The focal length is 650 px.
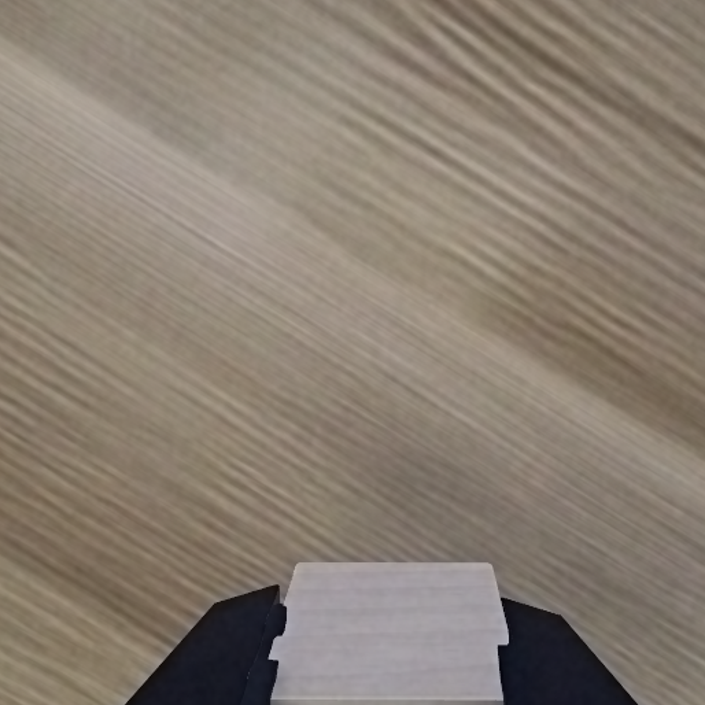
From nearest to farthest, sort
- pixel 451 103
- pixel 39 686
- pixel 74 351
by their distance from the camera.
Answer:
pixel 451 103, pixel 74 351, pixel 39 686

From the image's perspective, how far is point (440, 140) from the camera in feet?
0.527

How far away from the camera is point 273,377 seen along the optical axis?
0.178 m

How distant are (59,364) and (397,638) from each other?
13.3cm

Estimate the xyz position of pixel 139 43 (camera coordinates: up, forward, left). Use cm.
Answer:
(7.9, 16.2, 5.4)

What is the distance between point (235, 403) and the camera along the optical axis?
7.12 inches

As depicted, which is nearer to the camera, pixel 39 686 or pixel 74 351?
pixel 74 351

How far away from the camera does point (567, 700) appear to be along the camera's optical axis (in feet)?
0.241

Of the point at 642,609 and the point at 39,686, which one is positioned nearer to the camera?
the point at 642,609

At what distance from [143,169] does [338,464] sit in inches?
3.69

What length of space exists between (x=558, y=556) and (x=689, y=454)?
4.5cm

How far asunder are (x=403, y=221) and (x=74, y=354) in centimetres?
9.5

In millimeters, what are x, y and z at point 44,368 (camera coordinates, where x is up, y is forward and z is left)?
(-4, 183, 83)

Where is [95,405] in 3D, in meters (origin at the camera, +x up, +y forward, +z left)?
(-0.014, 0.184, 0.069)

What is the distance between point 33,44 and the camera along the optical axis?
0.540 ft

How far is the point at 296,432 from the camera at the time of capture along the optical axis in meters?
0.181

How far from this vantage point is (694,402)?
169 millimetres

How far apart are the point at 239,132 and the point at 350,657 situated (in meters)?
0.128

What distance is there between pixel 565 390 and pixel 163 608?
0.128 metres

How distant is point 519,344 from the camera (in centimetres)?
17.0

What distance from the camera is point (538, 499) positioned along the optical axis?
0.588ft

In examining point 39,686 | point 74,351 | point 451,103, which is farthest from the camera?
point 39,686

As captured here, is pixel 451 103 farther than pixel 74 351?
No
